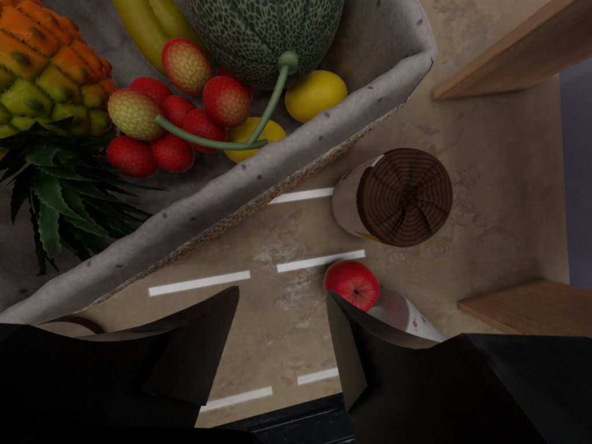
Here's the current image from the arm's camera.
1. In the actual world, the round green fruit at (x=262, y=60) is how far from the wooden shelf at (x=510, y=62)?
(1) 74.5 cm
(2) 16.4 cm
(3) 159.0 cm
(4) 35.0 cm
4
2. distance from camera to the round green fruit at (x=262, y=60)?
(1) 13.0 cm
(2) 7.8 cm
1
3. At what distance from the camera does the wooden shelf at (x=510, y=62) appear?
(1) 24.4 cm
(2) 12.2 cm
1
